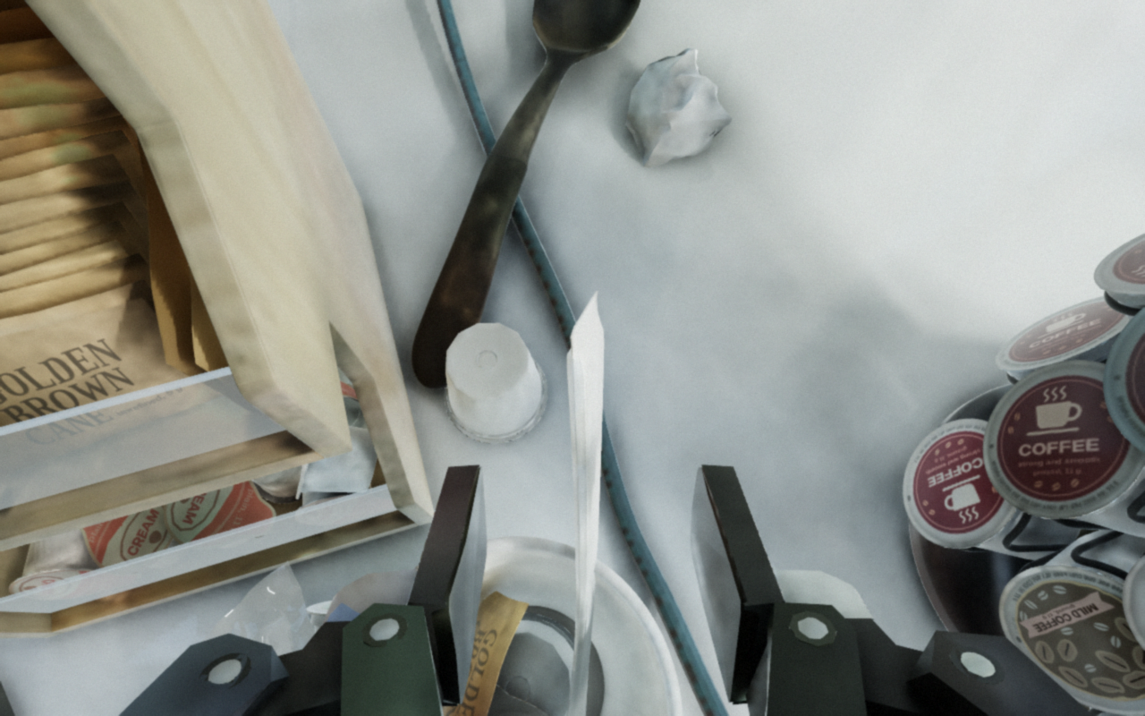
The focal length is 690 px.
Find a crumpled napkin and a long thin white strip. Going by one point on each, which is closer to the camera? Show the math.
Crumpled napkin: at (674, 115), depth ≈ 36.5 cm
Long thin white strip: at (590, 348), depth ≈ 13.3 cm
Comparison: 13.3 < 36.5
Closer to the camera: long thin white strip
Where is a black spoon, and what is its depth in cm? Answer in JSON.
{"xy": [481, 225], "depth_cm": 33.6}
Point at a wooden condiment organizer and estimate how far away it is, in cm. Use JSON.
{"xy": [223, 74], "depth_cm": 16.6}
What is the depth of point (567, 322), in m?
0.339
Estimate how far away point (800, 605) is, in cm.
9.4
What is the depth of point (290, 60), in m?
0.269
